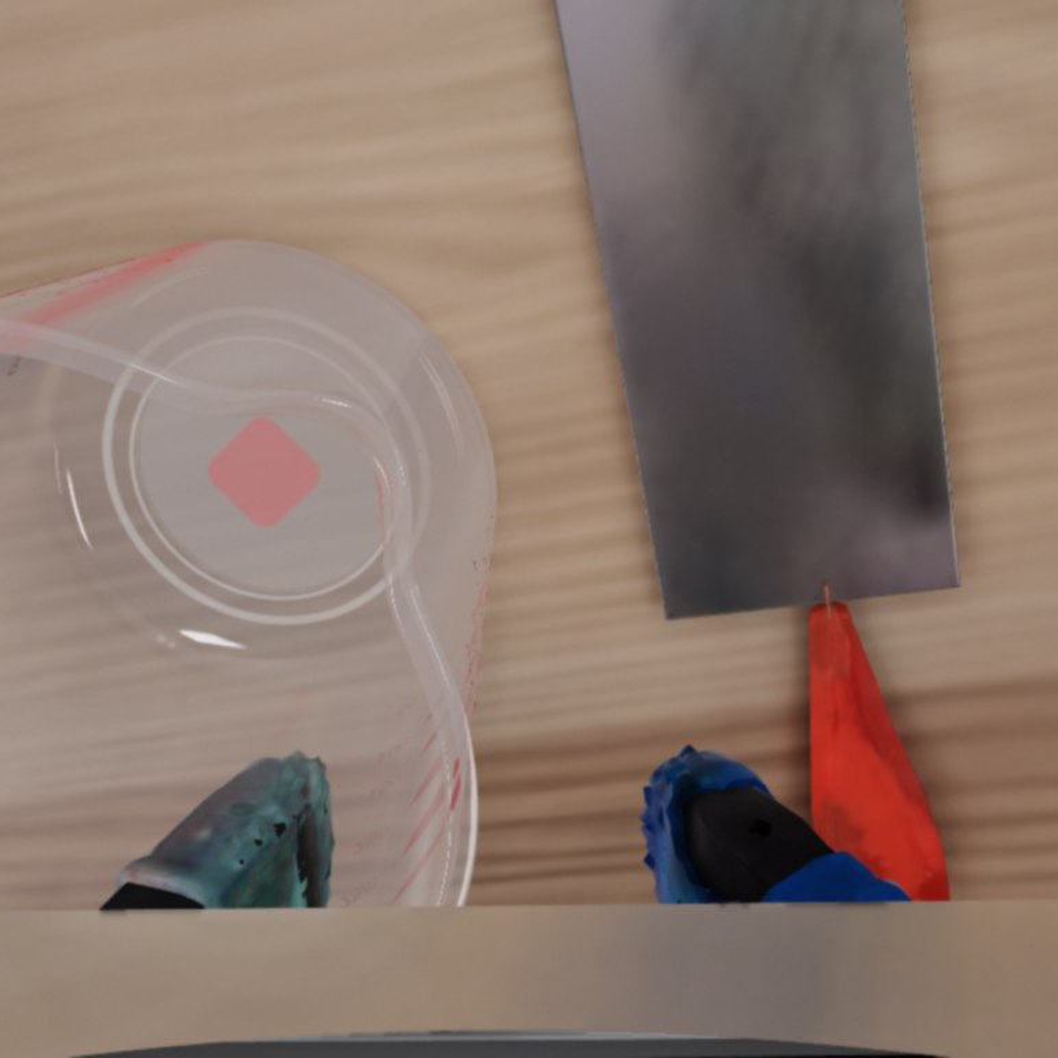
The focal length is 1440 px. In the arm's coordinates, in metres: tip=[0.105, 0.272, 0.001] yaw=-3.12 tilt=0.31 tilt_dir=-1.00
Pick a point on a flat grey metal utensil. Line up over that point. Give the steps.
Flat grey metal utensil: pixel (711, 285)
Spot straight below the gripper: (579, 449)
Offset right in the picture ≈ 0.019 m
Offset up in the picture ≈ 0.027 m
Picture right, in the arm's axes = (cos(yaw), sin(yaw)) = (cos(-3.12), sin(-3.12)) = (-1.000, -0.022)
Picture up, in the arm's axes = (-sin(yaw), cos(yaw)) = (0.022, -1.000)
Move = offset right × picture right + offset up × picture up = 0.019 × (-1.000, -0.022) + 0.027 × (0.022, -1.000) = (-0.018, -0.027) m
New position = tip + move = (0.105, 0.272) + (-0.018, -0.027) = (0.087, 0.245) m
Length of the move = √((-0.018)² + (-0.027)²) = 0.032 m
Lined up before the move (within 0.02 m)? 0.032 ≥ 0.02, so no
